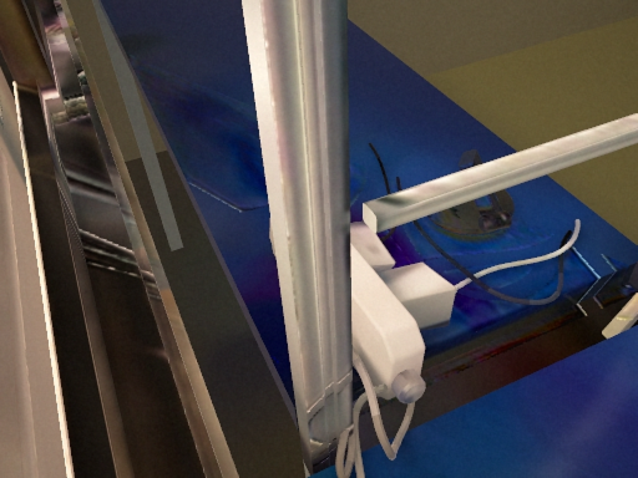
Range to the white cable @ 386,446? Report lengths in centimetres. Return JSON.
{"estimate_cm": 38.7}
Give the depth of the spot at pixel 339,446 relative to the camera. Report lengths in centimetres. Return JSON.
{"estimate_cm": 44.5}
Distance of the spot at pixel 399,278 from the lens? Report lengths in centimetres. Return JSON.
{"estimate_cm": 52.8}
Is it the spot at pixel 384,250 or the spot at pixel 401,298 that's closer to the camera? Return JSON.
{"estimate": "spot at pixel 401,298"}
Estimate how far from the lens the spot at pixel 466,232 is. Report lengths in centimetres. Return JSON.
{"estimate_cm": 63.9}
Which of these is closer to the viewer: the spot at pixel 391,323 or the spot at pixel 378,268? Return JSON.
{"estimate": "spot at pixel 391,323"}
